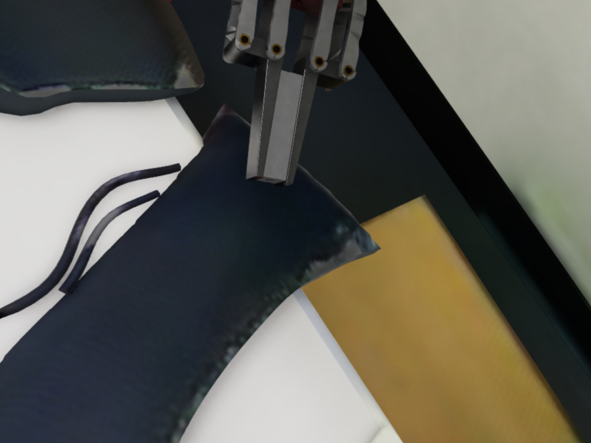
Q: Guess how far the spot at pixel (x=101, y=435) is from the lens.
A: ~1.0 feet.
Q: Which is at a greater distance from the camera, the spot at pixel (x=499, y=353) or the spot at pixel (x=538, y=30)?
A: The spot at pixel (x=538, y=30).
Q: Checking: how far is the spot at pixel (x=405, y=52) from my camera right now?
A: ~5.6 feet.
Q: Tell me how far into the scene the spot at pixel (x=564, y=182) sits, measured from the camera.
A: ~5.1 feet.
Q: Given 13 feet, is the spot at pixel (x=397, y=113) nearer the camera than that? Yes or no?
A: Yes.
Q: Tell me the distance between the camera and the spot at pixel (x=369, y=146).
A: ~5.4 feet.
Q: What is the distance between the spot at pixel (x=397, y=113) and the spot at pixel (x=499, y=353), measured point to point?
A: ~3.6 feet.
